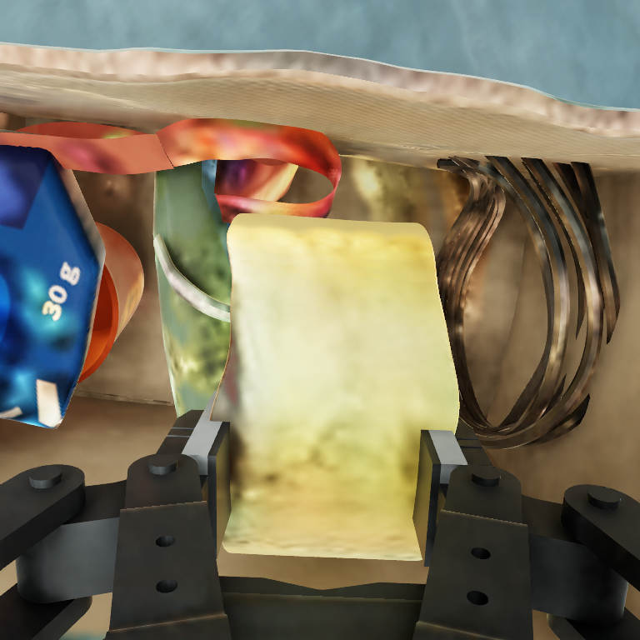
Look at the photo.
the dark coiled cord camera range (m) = 0.22
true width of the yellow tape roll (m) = 0.05
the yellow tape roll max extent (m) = 0.08
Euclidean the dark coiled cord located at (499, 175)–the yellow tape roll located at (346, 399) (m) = 0.12
